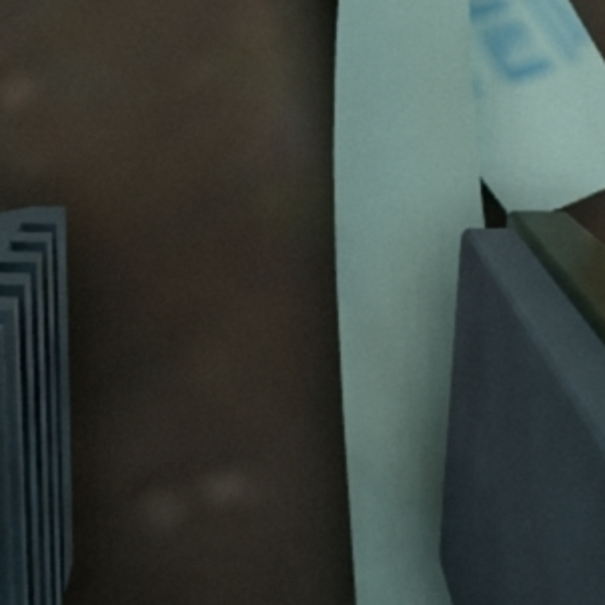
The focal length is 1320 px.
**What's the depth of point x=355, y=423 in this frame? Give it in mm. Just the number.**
95

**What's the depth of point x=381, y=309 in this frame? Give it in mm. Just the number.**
98

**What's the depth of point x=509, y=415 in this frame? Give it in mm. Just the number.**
66

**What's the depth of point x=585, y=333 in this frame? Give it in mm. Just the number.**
62

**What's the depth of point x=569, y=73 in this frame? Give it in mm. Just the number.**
107

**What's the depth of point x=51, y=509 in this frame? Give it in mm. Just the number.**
77

